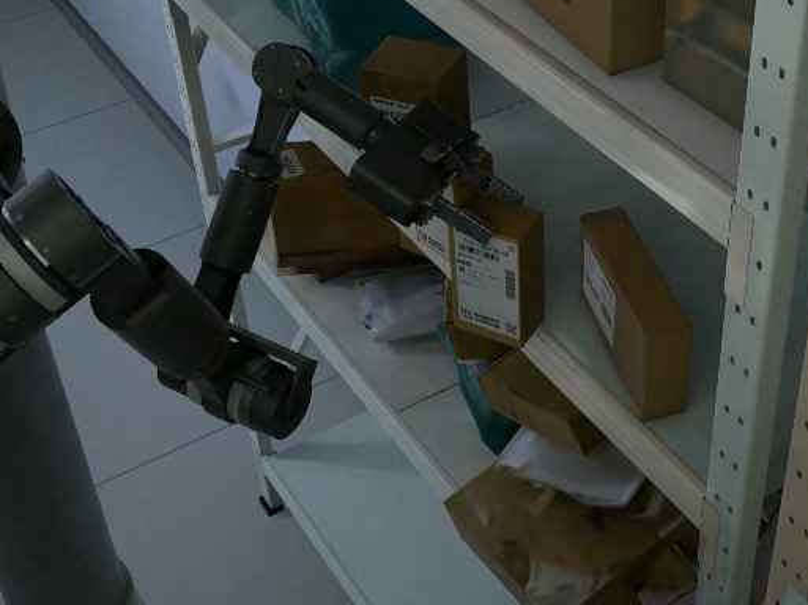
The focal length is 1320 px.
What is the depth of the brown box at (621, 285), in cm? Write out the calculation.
Real size ≈ 24.0 cm
Edges: (586, 214), (685, 411)
Apparent size = √((685 − 586)² + (411 − 214)²) = 220 px
Distance from the camera = focal length × real size / apparent size = 1320 × 24.0 / 220 = 144.0 cm
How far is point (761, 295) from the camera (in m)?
1.081
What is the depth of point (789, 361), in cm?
143.0
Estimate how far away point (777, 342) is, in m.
1.117
